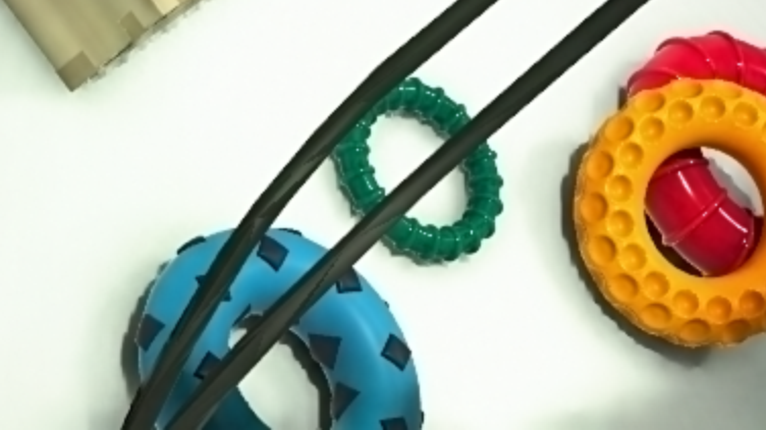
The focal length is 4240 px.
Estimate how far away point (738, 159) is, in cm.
140.0
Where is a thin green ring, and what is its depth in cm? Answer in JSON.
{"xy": [477, 162], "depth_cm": 136.9}
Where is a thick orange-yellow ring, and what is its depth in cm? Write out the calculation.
Position in the image: (697, 111)
Edge pixels: (703, 79), (703, 343)
Size in the image = 343 − 79 = 264 px
True size ≈ 8.7 cm
Distance = focal length × true size ÷ size in the image = 4240 × 8.7 ÷ 264 = 139.7 cm
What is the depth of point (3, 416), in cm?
122.1
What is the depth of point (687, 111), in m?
1.387
